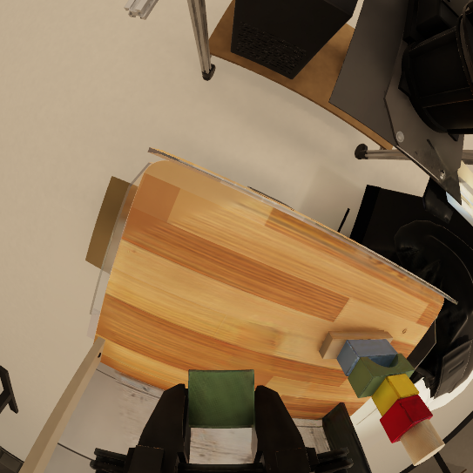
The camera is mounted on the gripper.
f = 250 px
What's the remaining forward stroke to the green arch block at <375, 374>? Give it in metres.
0.048 metres

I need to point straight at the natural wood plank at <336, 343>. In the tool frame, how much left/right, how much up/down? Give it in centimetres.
right 11.9 centimetres, then down 6.7 centimetres

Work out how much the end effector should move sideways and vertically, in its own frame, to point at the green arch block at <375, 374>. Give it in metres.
right 0.136 metres, then down 0.063 metres

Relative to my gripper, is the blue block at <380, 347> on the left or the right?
right

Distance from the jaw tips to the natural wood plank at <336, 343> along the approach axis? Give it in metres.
0.103 metres

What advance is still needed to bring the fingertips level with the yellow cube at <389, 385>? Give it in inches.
1.3 inches

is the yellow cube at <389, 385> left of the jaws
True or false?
false

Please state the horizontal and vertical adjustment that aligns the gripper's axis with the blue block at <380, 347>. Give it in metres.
right 0.167 metres, then down 0.069 metres

